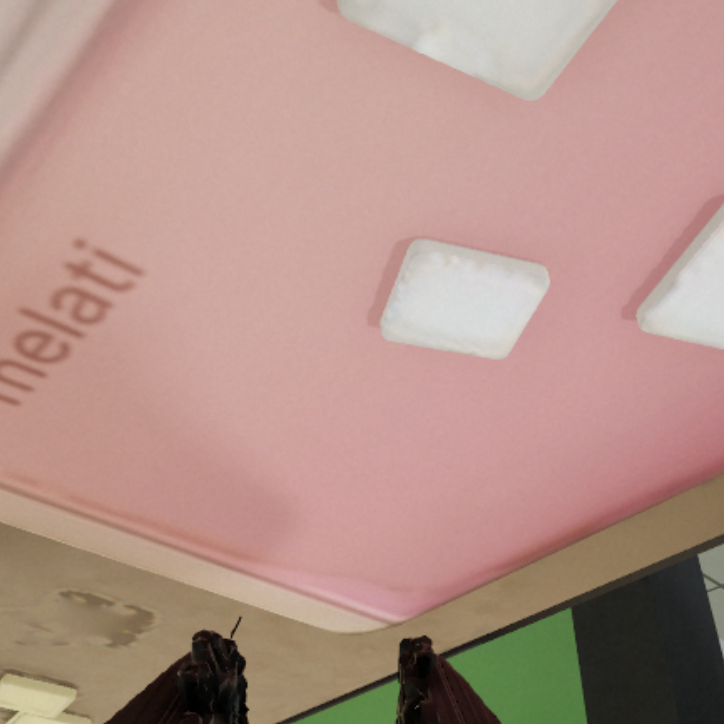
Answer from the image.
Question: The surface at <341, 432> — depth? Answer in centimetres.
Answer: Around 9.5 centimetres.

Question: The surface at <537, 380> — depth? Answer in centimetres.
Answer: Around 8.9 centimetres.

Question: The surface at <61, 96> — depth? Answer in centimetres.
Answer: Around 6.3 centimetres.

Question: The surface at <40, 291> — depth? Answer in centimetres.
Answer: Around 7.8 centimetres.

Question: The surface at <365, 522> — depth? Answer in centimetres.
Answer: Around 11.0 centimetres.

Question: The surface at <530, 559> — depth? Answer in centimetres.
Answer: Around 11.8 centimetres.

